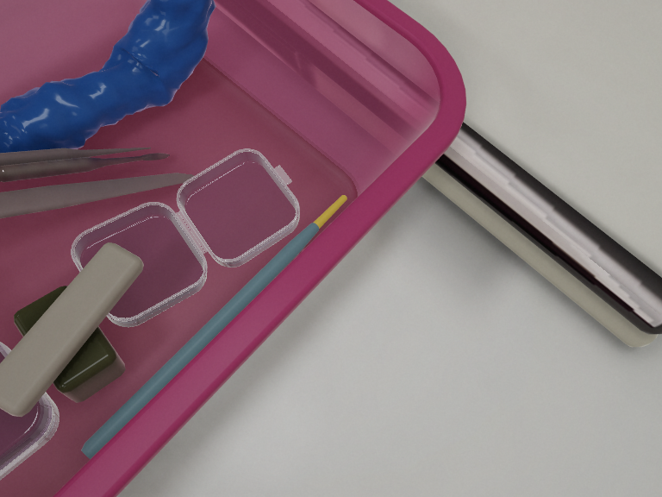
**I want to know how far the grey-beige rectangular bar at (46, 340) is from the camera. In inches, please.**
5.1 in.

**Guess how far the grey metal utensil at (8, 207) is from the lens. In inches, please.**
5.4 in.

**Work out how far the spot at pixel (596, 208) is from the camera's viewpoint. In inches, please.**
6.8 in.

**What's the depth of the small clear hinged box at (215, 202) in this frame? In inches, please.**
7.1 in.

**How far is the grey-beige rectangular bar at (46, 340) away from the grey metal utensil at (8, 207)? In inches, please.**
1.5 in.

**What depth does the camera see the spot at pixel (243, 355) at? In inches, please.**
3.9 in.

**depth from camera for the spot at pixel (203, 396)
In inches, please.**
3.7 in.

